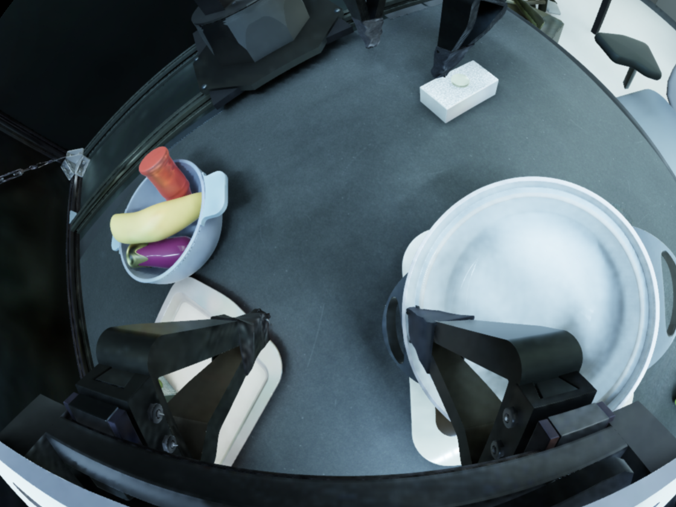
How far does the white rectangular block @ (477, 88) lie from the point of view of this shot?
approx. 21.7 centimeters
Any idea how far the spot at (79, 87) is from the white rectangular block @ (477, 88)?
approx. 60.0 centimeters
Are the camera and the spot at (75, 291) separated by more than 20 centimeters?
yep
Give me the depth of the spot at (355, 172).
approx. 24.9 centimeters
How far back from the lens is the spot at (79, 87)?
approx. 32.1 centimeters
Between the spot at (189, 74) and the spot at (320, 34), what's closest to the camera?
the spot at (320, 34)
How much distance lies between the spot at (393, 354) and the spot at (189, 74), point to point?
approx. 49.7 centimeters
